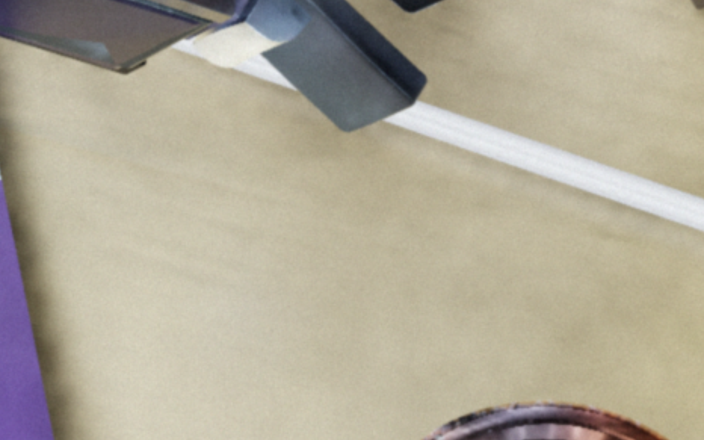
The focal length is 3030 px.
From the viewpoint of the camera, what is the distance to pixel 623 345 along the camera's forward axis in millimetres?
566

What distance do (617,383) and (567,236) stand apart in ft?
0.114

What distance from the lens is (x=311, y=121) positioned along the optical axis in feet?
1.954

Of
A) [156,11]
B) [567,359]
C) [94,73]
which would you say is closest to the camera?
[156,11]

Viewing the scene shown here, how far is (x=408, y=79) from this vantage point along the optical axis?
0.559 meters

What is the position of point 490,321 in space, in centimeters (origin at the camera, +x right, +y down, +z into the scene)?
(2.6, 1.9, 56.8)

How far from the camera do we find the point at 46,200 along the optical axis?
0.580 metres

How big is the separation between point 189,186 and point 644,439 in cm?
14.9

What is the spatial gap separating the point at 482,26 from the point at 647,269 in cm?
6.8

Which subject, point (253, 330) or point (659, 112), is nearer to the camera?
point (253, 330)

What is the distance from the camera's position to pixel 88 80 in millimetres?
599

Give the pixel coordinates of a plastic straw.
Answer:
(431, 126)

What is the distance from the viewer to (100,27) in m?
0.529

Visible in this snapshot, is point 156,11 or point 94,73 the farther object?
point 94,73

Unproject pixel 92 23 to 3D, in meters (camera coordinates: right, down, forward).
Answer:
(-0.045, -0.034, 0.527)

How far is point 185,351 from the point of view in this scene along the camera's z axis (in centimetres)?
56.0

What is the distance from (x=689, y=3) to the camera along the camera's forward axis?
0.620 metres
